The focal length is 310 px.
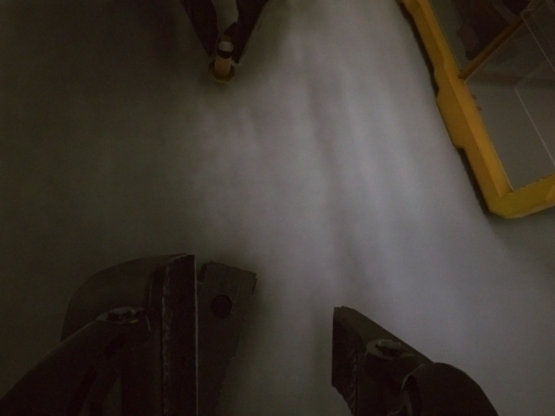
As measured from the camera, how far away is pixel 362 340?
8.0 cm

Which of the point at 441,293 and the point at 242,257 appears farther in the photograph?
the point at 441,293

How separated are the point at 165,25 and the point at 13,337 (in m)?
0.230

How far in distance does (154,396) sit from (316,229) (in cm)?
15.8

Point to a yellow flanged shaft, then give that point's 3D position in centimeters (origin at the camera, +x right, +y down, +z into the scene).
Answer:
(222, 68), at (-3.7, -9.5, 20.7)

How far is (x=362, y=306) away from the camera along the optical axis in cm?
19.8

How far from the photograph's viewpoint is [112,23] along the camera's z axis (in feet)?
0.753

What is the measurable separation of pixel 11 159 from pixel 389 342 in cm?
21.5

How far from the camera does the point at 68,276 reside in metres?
0.161

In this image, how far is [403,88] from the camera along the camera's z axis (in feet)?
0.954

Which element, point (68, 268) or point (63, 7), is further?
point (63, 7)

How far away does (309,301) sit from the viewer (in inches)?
7.47

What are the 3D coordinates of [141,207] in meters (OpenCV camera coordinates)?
(-0.082, 0.000, 0.184)

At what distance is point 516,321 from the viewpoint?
224 millimetres

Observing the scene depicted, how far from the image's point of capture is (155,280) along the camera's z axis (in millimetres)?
73

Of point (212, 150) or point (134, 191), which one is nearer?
point (134, 191)

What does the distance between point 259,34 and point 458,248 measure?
241mm

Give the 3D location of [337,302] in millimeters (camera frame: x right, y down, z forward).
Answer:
(38, 60, 194)
